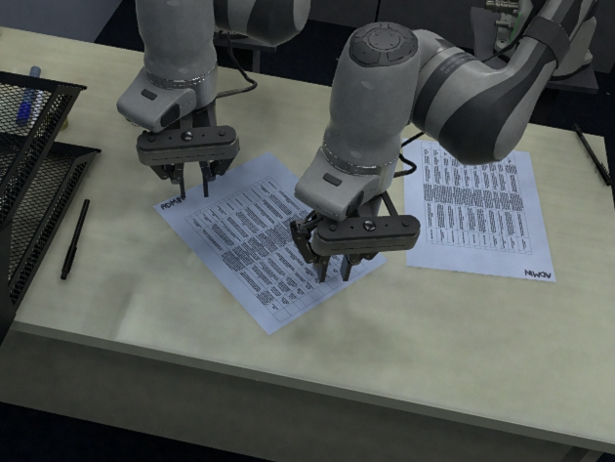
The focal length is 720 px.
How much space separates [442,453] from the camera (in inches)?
42.84

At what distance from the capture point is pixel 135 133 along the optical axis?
3.822 ft

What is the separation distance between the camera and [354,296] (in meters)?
0.984

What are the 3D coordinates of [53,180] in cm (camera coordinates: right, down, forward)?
(-37.6, -7.5, 106.3)

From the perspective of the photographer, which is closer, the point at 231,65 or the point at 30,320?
the point at 30,320

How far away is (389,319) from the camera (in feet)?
3.158

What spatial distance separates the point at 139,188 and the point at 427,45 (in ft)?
1.697

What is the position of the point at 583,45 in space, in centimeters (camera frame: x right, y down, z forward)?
(51.1, -34.3, 133.9)

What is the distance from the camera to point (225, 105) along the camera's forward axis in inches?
48.51

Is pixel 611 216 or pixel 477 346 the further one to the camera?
pixel 611 216

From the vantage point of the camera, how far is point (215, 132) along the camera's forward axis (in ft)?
2.863

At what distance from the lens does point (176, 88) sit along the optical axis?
33.67 inches

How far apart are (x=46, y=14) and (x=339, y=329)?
1687 millimetres

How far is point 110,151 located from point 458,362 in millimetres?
619

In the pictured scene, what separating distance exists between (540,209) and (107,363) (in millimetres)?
707

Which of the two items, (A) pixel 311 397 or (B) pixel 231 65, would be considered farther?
(B) pixel 231 65

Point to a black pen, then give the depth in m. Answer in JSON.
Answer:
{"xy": [82, 216], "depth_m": 1.024}

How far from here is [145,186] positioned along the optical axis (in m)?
1.088
